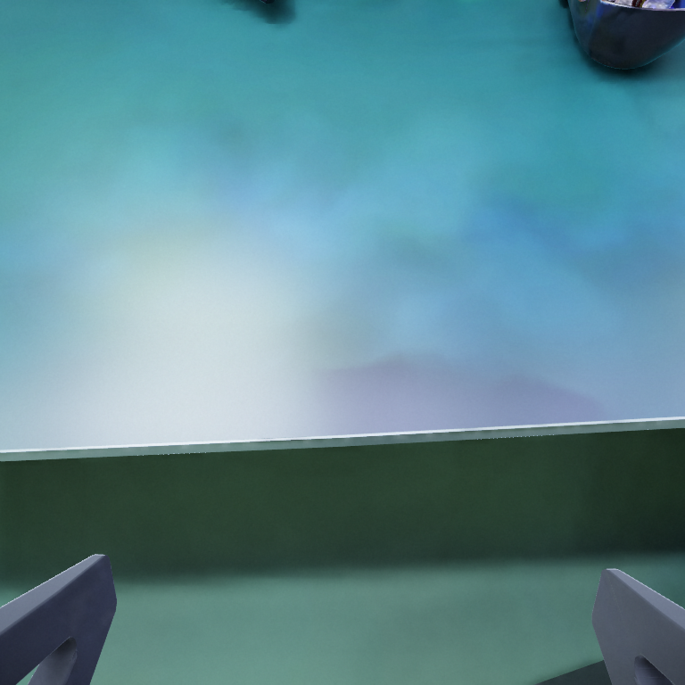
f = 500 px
From the viewpoint of this photo, the spot at (433, 135) is 31.5 cm away.
Looking at the spot at (258, 553) and the spot at (362, 188), the camera sits closer to the spot at (362, 188).
In this image, the depth of the spot at (626, 371) is roughly 25.8 cm.
Looking through the camera, the spot at (510, 540) is about 93.4 cm away.
